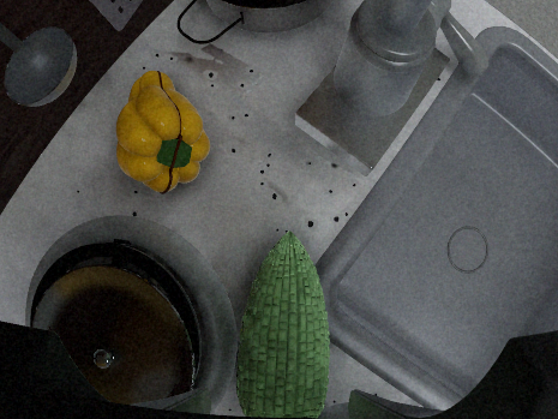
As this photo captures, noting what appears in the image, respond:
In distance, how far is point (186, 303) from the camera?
0.18 meters

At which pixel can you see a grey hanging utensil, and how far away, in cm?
[55, 67], 15.9 cm

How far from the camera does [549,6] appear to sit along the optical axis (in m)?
0.76

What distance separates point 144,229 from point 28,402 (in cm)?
16.7

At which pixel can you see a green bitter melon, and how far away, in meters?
(292,295), 0.162 meters

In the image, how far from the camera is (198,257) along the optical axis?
0.20 meters

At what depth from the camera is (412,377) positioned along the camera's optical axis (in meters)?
0.19

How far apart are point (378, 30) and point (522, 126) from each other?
0.20 metres

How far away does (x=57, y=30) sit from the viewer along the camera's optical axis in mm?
147

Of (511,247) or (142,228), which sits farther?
(511,247)

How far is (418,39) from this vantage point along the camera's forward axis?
0.14 metres

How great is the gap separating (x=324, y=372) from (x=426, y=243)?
14.1cm

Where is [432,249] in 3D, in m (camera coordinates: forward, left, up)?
(0.263, -0.108, -0.029)

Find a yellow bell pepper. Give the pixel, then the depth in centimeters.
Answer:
(167, 125), 16.4 centimeters

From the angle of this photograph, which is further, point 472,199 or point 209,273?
point 472,199

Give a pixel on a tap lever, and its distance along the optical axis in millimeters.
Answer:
[474,58], 184 millimeters

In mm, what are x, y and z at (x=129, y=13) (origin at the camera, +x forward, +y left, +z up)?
(184, 82, 105)

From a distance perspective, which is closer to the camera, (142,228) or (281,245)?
(281,245)

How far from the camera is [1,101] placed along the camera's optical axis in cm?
15.9

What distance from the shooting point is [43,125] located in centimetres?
20.0

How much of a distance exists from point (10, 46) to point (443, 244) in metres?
0.29
